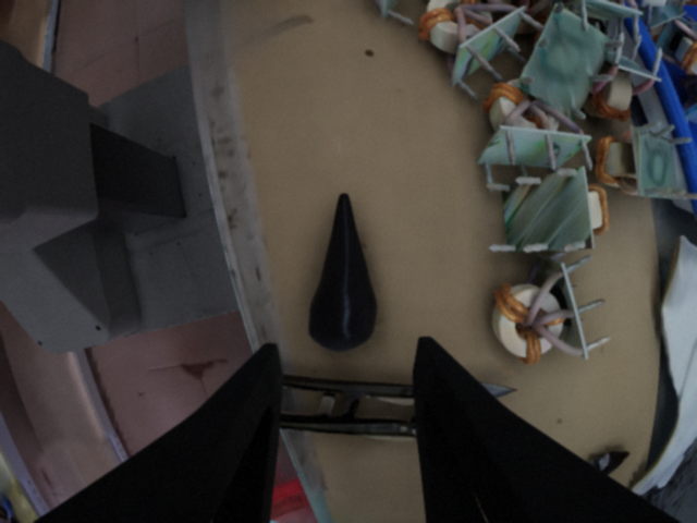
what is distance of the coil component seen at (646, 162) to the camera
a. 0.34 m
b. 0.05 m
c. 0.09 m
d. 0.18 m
c. 0.09 m
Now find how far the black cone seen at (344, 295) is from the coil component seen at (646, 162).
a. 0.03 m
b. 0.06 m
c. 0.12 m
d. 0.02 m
c. 0.12 m
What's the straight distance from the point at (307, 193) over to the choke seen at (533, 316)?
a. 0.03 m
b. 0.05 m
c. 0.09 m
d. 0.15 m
c. 0.09 m
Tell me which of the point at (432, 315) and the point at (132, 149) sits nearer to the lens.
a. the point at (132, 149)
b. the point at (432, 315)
b. the point at (432, 315)
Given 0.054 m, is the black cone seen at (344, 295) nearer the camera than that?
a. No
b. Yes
a. No
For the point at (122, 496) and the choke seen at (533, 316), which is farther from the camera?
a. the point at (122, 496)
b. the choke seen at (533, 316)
b. the choke seen at (533, 316)
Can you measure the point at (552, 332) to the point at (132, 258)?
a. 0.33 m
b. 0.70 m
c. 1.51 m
b. 0.70 m
